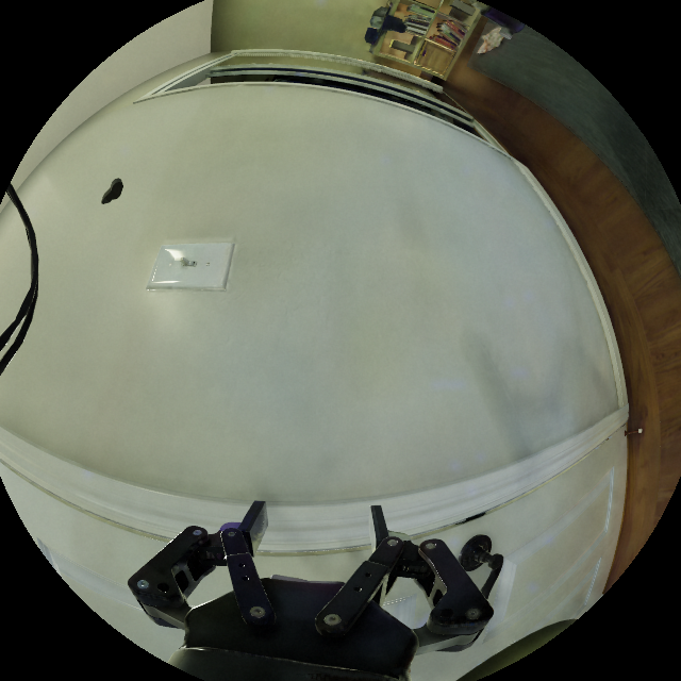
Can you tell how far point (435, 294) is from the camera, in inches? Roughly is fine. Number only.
15
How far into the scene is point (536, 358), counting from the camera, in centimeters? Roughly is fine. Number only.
40
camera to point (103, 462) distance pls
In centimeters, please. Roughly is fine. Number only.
19
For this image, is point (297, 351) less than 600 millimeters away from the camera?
yep
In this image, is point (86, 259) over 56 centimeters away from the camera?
nope
